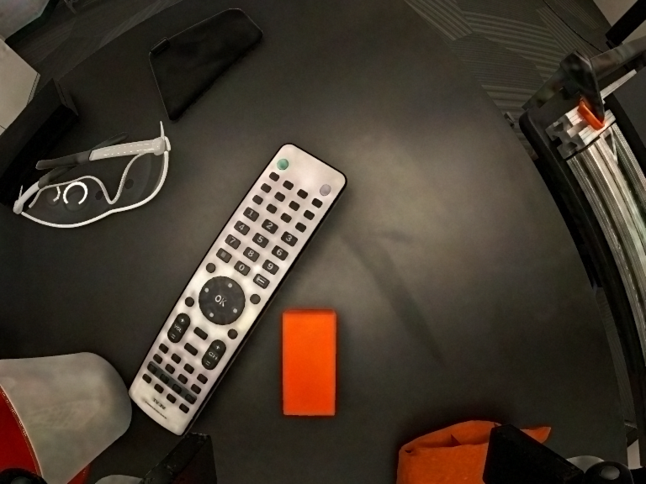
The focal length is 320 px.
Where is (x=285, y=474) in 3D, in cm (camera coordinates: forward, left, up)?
(18.2, 2.7, -16.5)

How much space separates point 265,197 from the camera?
18.8 centimetres

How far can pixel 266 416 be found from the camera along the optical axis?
18.9 cm

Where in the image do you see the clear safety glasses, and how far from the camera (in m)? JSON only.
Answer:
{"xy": [71, 207], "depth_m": 0.201}

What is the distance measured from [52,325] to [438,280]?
12.28 inches

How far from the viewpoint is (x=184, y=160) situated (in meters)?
0.214

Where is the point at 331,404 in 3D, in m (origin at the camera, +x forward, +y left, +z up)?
(0.162, -0.005, -0.092)

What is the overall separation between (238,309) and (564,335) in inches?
9.85

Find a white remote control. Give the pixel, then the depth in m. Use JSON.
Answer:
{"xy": [230, 308], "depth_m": 0.177}

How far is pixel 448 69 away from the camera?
9.02 inches

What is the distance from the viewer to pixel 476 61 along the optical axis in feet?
3.970

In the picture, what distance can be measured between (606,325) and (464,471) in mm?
1527

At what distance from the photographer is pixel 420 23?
0.778ft

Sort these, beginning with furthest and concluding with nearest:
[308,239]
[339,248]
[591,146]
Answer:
[591,146] > [339,248] > [308,239]

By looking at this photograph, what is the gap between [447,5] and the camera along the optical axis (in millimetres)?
1277

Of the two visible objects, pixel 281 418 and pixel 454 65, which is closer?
pixel 281 418

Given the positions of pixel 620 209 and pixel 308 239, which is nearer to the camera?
pixel 308 239

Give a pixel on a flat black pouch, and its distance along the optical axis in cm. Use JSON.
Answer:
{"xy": [192, 55], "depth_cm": 21.1}

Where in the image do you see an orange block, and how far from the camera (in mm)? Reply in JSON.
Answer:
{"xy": [301, 386], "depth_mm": 164}

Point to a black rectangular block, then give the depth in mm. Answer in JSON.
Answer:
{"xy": [28, 146], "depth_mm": 189}

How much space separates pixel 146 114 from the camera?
22.0 centimetres

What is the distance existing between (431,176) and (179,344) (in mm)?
204
